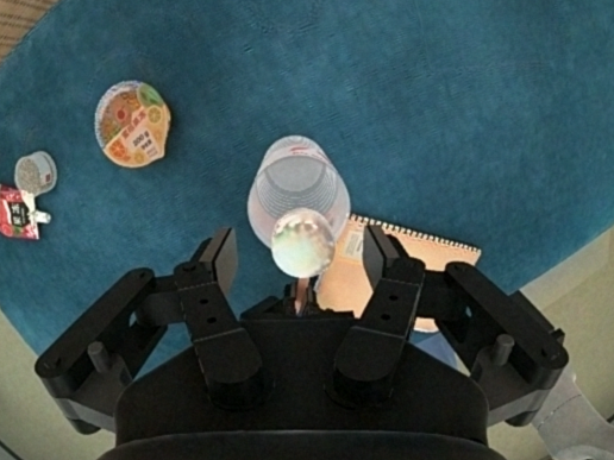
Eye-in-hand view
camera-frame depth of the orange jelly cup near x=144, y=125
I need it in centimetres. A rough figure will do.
around 29 cm
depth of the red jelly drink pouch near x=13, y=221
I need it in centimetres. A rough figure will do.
around 36 cm
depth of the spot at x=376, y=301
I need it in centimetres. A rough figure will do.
around 8 cm
